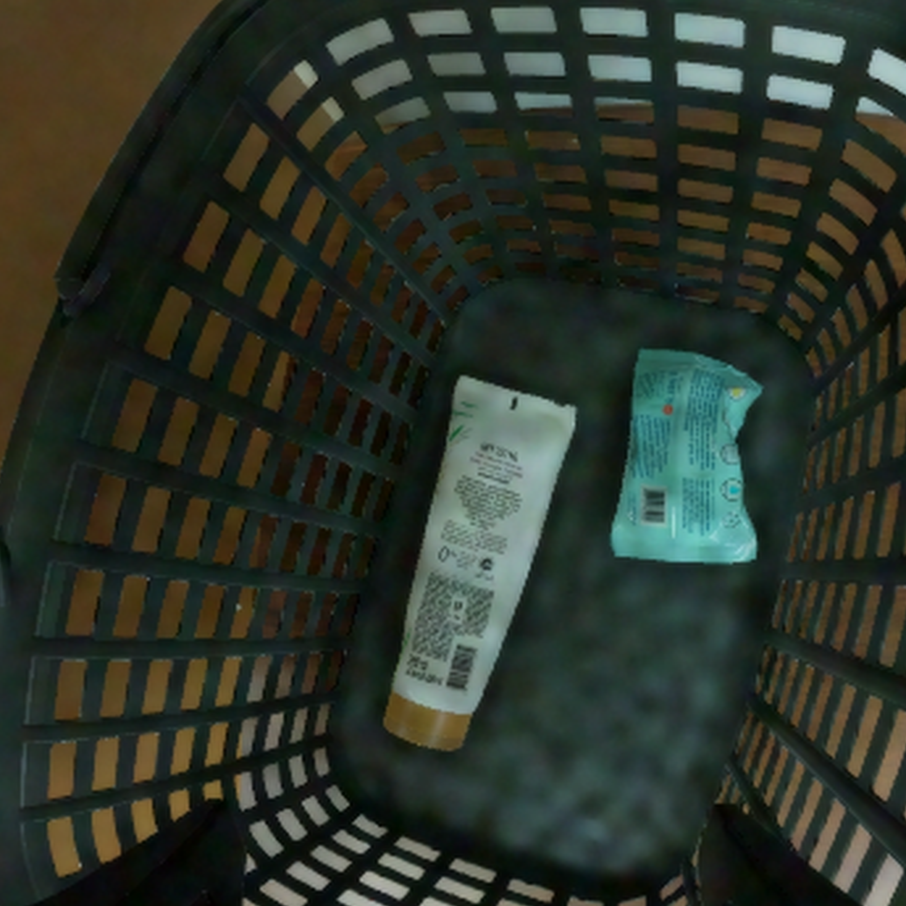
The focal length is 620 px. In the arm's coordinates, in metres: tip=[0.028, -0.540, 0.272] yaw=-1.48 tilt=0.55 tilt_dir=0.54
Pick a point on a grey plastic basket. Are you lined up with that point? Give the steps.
Grey plastic basket: at (537, 783)
Spot straight below the gripper: (611, 653)
Gap right in the image ≈ -0.044 m
Gap up in the image ≈ -0.081 m
Image right, in the arm's axes = (cos(yaw), sin(yaw)) = (cos(-1.48), sin(-1.48)) = (0.091, -0.996)
Image up, in the arm's axes = (-sin(yaw), cos(yaw)) = (0.996, 0.091)
Move = gap right × image right + gap up × image up = -0.044 × (0.091, -0.996) + (-0.081) × (0.996, 0.091) = (-0.085, 0.036) m
Target = tip + move = (0.028, -0.540) + (-0.085, 0.036) = (-0.057, -0.504) m
Length of the move = √((-0.085)² + 0.036²) = 0.092 m
Lined up (within 0.02 m)? 0.092 ≥ 0.02, so no
